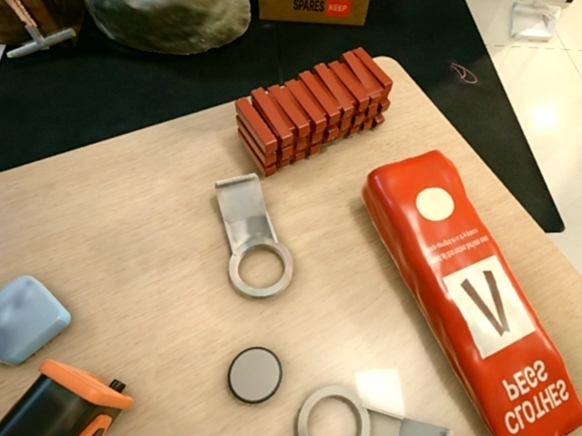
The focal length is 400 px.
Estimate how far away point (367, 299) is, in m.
0.44
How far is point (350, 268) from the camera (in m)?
0.45
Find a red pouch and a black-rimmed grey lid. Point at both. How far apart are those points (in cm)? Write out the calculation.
Red pouch: at (489, 357), depth ≈ 37.9 cm
Black-rimmed grey lid: at (258, 374), depth ≈ 37.4 cm
Gap across the image ≈ 21.6 cm
Depth gap = 37.9 - 37.4 = 0.5 cm
Total distance = √(gap across the image² + depth gap²) = √(21.6² + 0.5²) = 21.6 cm
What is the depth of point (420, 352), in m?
0.42
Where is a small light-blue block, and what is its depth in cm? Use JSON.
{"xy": [37, 322], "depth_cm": 35.4}
